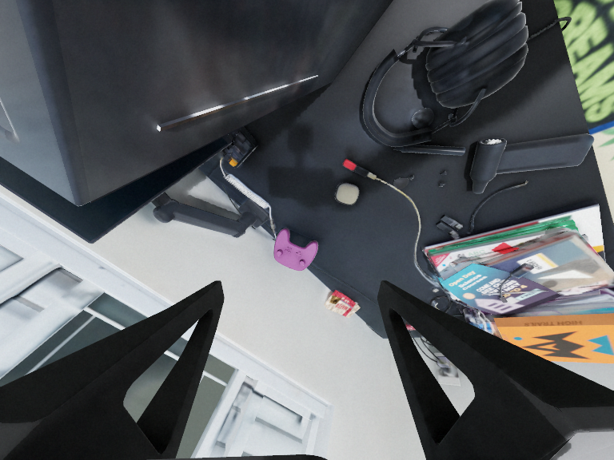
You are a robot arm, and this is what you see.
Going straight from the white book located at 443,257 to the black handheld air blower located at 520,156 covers 10.3 inches.
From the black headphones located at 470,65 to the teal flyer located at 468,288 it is 19.4 inches.
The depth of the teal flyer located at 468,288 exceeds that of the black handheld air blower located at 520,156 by 6.5 inches.
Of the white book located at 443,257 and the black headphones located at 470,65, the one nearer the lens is the black headphones.
